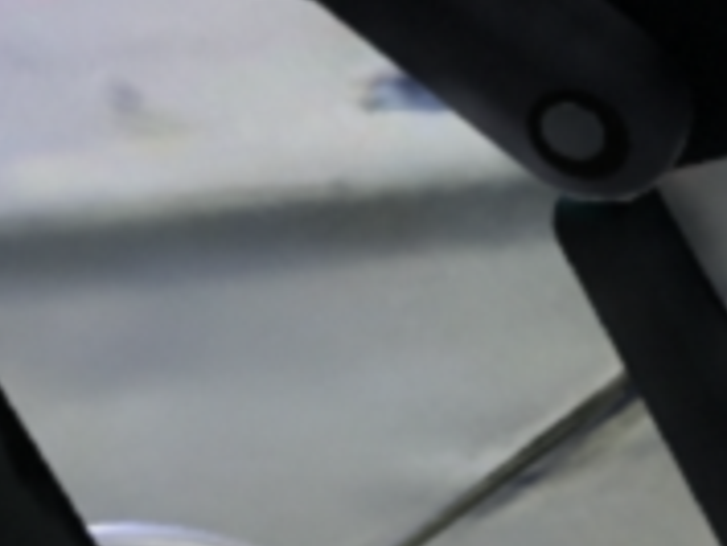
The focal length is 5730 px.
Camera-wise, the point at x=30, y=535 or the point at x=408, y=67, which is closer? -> The point at x=408, y=67.
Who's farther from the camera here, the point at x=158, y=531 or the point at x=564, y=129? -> The point at x=158, y=531.
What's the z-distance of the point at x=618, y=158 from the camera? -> 35.5 cm.
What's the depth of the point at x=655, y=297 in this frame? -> 36.4 cm.
